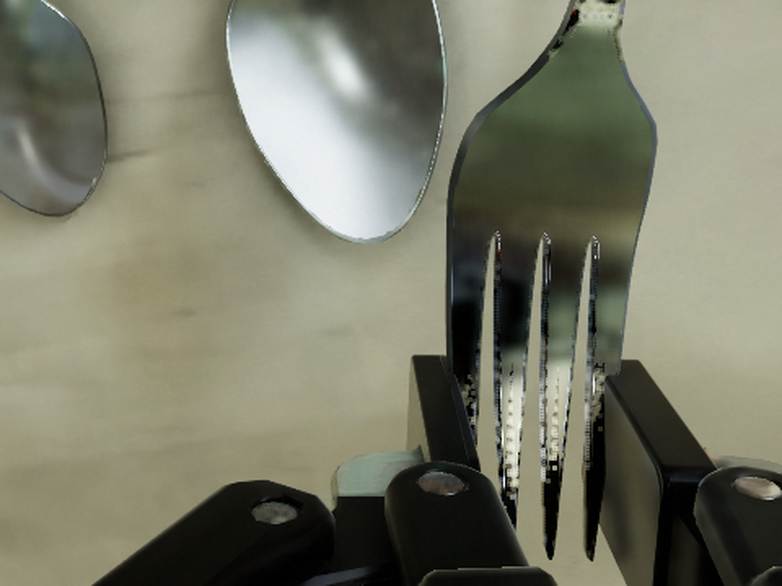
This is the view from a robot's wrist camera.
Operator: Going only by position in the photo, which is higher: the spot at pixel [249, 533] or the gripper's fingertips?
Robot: the gripper's fingertips
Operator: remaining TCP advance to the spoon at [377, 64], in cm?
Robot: around 7.1 cm
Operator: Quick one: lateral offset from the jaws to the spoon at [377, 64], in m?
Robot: left by 0.019 m
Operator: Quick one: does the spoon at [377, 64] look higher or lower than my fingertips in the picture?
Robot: higher
